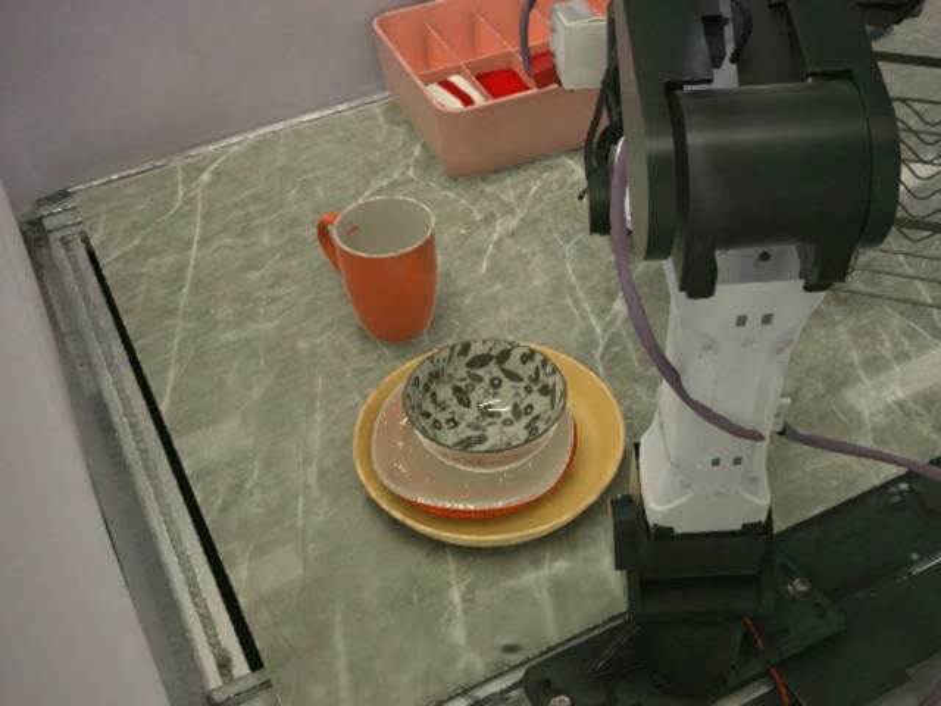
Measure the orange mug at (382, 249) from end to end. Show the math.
True span ≈ 12.2 cm
Edge pixels: (365, 200), (415, 338)
Span in the image = sqrt((415 - 365)^2 + (338 - 200)^2) = 147 px
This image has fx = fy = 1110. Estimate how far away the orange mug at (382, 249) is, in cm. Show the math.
Depth = focal length * true span / span in the image = 1110 * 12.2 / 147 = 92.1 cm
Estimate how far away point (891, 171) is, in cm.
39.4
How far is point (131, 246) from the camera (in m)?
1.06
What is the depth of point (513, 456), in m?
0.76
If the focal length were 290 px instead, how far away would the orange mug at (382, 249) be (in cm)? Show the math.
Depth = focal length * true span / span in the image = 290 * 12.2 / 147 = 24.1 cm
